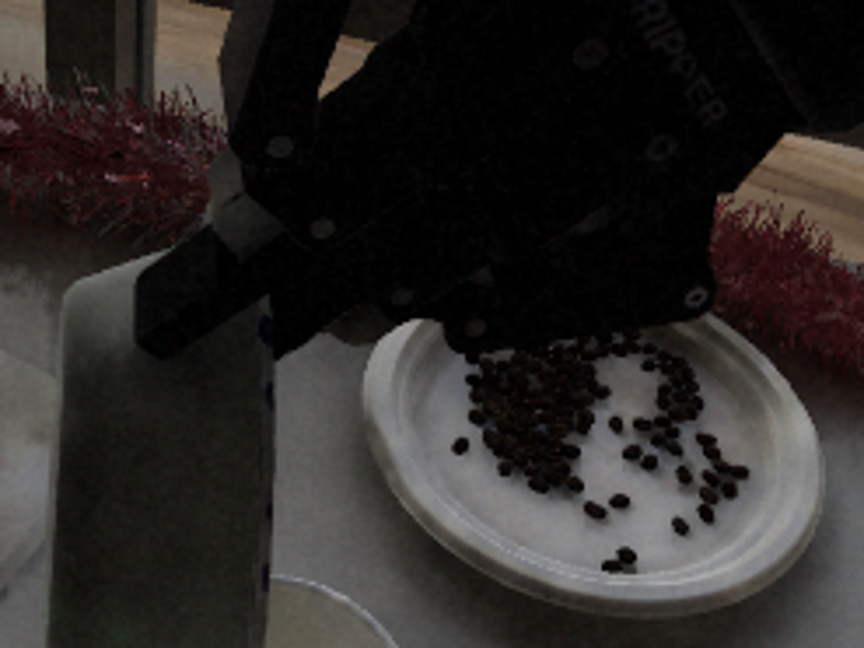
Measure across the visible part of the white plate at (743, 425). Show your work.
Actual span: about 21.1 cm
Edge pixels: (381, 473), (824, 462)
Span in the image = sqrt((824 - 381)^2 + (473 - 462)^2) = 443 px
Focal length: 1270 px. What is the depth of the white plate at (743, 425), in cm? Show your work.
Distance = focal length * actual span / span in the image = 1270 * 21.1 / 443 = 60.5 cm
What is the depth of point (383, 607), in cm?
51.6
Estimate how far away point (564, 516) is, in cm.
57.1
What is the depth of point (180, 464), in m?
0.234
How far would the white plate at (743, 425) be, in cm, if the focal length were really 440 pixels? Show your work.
Distance = focal length * actual span / span in the image = 440 * 21.1 / 443 = 21.0 cm
